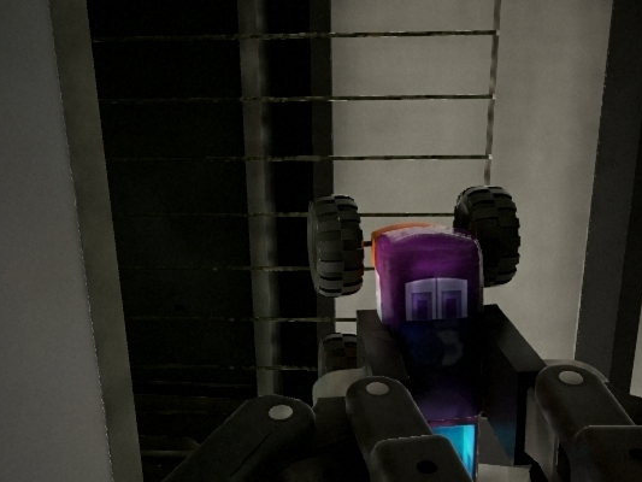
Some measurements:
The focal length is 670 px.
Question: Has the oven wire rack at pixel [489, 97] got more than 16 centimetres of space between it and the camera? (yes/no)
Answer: yes

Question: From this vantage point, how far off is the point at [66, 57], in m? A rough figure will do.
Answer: 0.16 metres

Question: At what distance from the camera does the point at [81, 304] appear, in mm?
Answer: 166 millimetres

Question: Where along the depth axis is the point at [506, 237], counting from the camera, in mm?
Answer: 167 millimetres

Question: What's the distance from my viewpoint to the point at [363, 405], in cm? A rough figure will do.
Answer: 12 centimetres

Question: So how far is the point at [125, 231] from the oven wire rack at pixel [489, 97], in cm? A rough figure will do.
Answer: 20 centimetres

